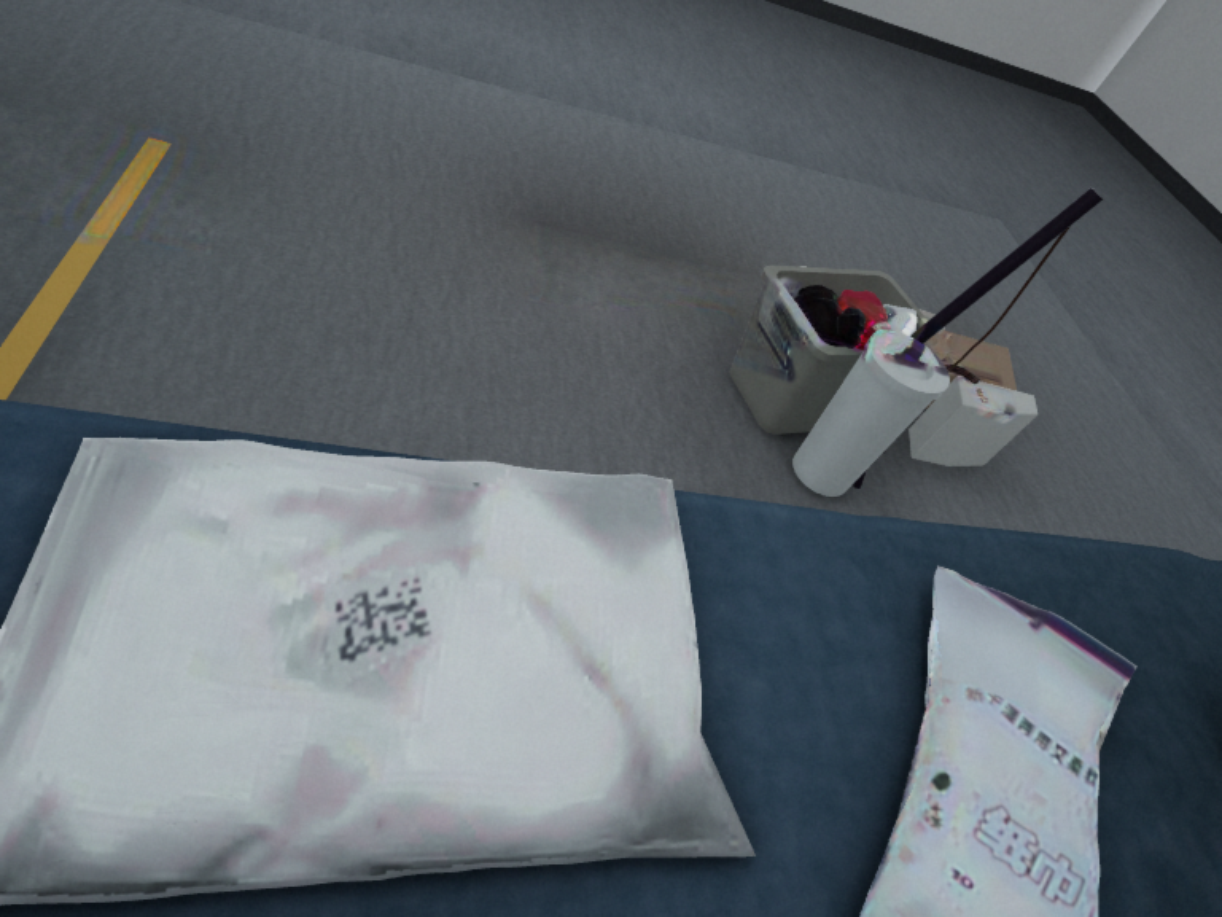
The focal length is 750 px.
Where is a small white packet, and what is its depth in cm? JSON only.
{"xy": [977, 854], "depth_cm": 31.4}
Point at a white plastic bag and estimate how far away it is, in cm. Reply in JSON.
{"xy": [204, 728], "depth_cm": 25.2}
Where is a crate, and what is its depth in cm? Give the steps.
Location: (805, 320)
Edges: (759, 293), (901, 432)
Span in the image = √((901 − 759)² + (432 − 293)²) = 199 px
Physical span ≈ 41.7 cm
Distance = focal length × physical span / span in the image = 750 × 41.7 / 199 = 157.2 cm
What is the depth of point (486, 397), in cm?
146.2
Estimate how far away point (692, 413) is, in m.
1.617
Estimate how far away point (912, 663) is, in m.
0.407
